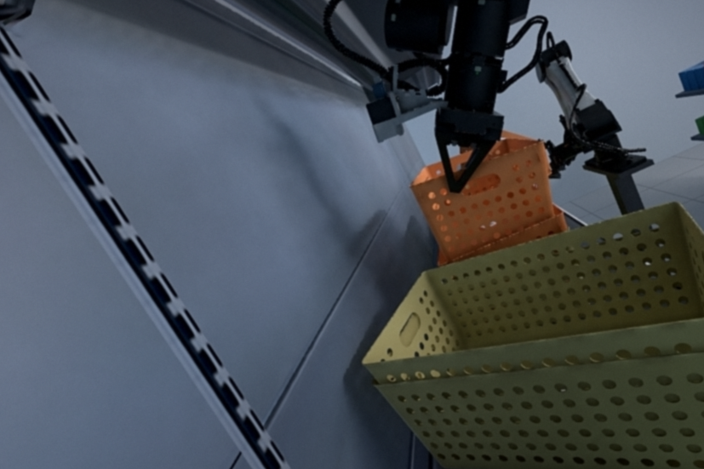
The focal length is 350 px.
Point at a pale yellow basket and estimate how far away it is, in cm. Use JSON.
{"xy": [516, 353], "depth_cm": 24.8}
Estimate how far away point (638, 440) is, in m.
0.240
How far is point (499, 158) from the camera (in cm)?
41.4
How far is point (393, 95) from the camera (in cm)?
38.5
